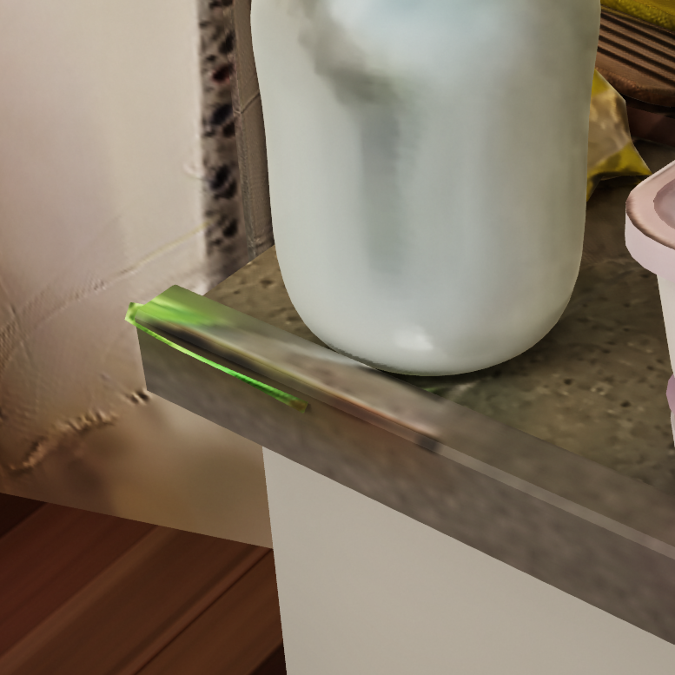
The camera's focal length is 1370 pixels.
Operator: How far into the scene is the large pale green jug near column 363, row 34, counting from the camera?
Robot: 50.6 centimetres
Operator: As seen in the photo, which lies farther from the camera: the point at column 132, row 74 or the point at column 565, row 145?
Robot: the point at column 132, row 74
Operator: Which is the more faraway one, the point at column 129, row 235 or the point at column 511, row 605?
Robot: the point at column 129, row 235
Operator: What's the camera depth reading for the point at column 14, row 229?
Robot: 164.1 centimetres
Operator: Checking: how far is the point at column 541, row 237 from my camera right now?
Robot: 57.1 centimetres
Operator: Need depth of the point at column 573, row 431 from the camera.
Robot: 58.3 centimetres
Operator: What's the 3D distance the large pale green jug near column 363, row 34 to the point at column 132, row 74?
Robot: 97.4 centimetres
